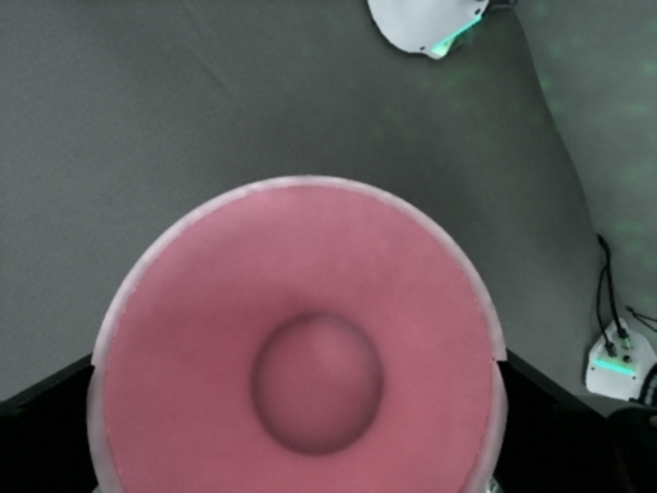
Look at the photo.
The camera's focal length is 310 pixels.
Point column 533, row 277 — depth? No need to be exact. Use a full sentence.
The range from the camera to point column 533, row 277 is 68 centimeters.

So how much further back is point column 345, row 376 than point column 263, row 265, then? No need to be exact. Use a full sentence.
Taking point column 263, row 265 as the reference, point column 345, row 376 is farther away by 3 centimeters.

I want to know how far point column 599, row 257 is from the camera. No need to be exact. Use a full sentence.
From the lens, point column 599, row 257 is about 81 centimeters away.

please estimate depth for point column 239, row 117
No need to be exact. Use a full sentence.
Looking through the camera, point column 239, row 117 is about 36 centimeters away.

what's the real distance point column 345, row 376 to point column 533, row 277
No need to be exact. Use a full sentence.
The segment joining point column 345, row 376 and point column 533, row 277 has a length of 71 centimeters.

Tell me the distance from the camera to point column 521, row 136. No need to be exact. Use a full sentence.
The camera's distance to point column 521, row 136 comes out to 60 centimeters.

Say the depth of point column 412, row 257. No need to be exact. Use a full sentence.
The camera is separated from point column 412, row 257 by 8 centimeters.

